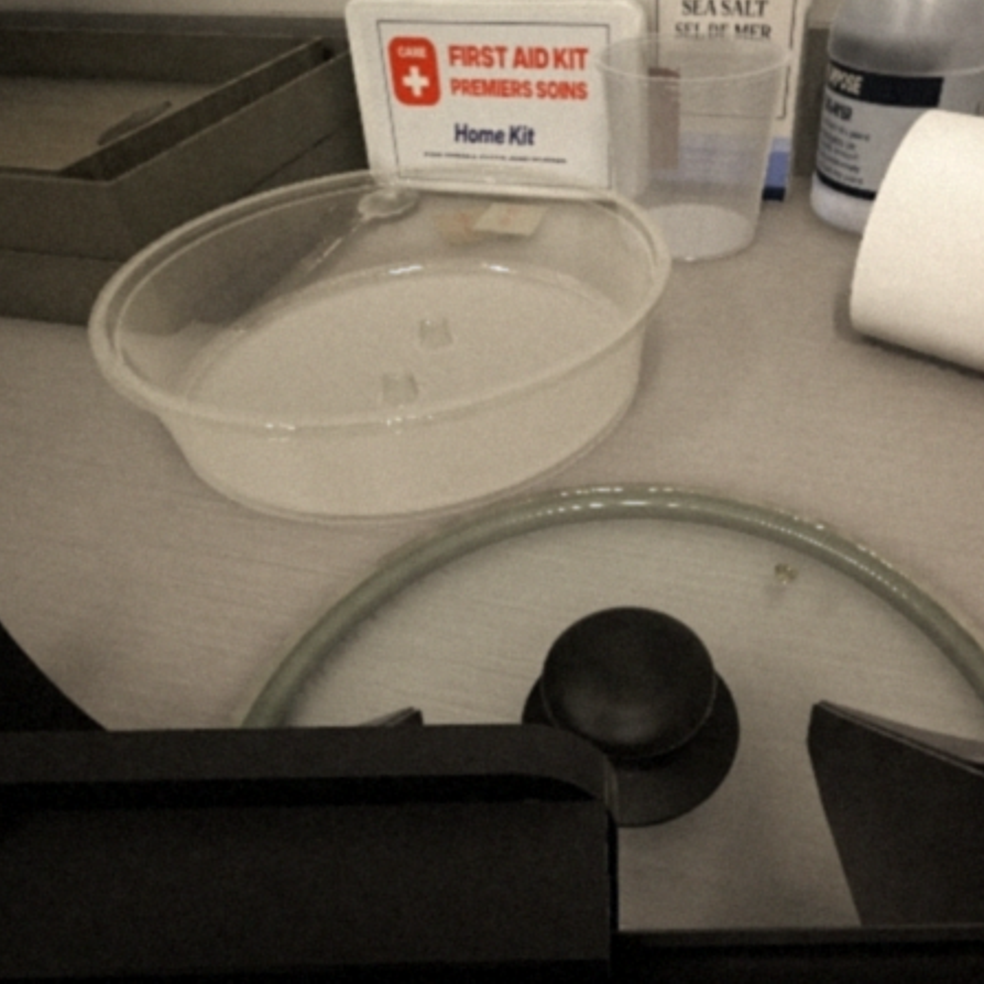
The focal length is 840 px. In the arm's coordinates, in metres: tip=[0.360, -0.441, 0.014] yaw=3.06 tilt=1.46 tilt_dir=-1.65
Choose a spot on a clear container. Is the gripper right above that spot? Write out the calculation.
Clear container: at (335, 320)
Going straight down, the gripper lands at: (624, 875)
Error right in the image ≈ -0.152 m
Error up in the image ≈ 0.325 m
Image right, in the arm's axes = (cos(yaw), sin(yaw)) = (cos(3.06), sin(3.06)) = (-0.997, 0.082)
Image up, in the arm's axes = (-sin(yaw), cos(yaw)) = (-0.082, -0.997)
Move = error right * image right + error up * image up = -0.152 * (-0.997, 0.082) + 0.325 * (-0.082, -0.997) = (0.125, -0.336) m
Goal = tip + move = (0.360, -0.441) + (0.125, -0.336) = (0.485, -0.777) m
Length of the move = sqrt(0.125^2 + (-0.336)^2) = 0.358 m
Lined up (within 0.02 m)? 0.358 >= 0.02, so no
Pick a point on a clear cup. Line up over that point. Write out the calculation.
Clear cup: at (705, 177)
Going straight down, the gripper lands at: (624, 875)
Error right in the image ≈ 0.060 m
Error up in the image ≈ 0.382 m
Image right, in the arm's axes = (cos(yaw), sin(yaw)) = (cos(3.06), sin(3.06)) = (-0.997, 0.082)
Image up, in the arm's axes = (-sin(yaw), cos(yaw)) = (-0.082, -0.997)
Move = error right * image right + error up * image up = 0.060 * (-0.997, 0.082) + 0.382 * (-0.082, -0.997) = (-0.091, -0.376) m
Goal = tip + move = (0.360, -0.441) + (-0.091, -0.376) = (0.269, -0.817) m
Length of the move = sqrt((-0.091)^2 + (-0.376)^2) = 0.387 m
Lined up before the move (within 0.02 m)? 0.387 >= 0.02, so no
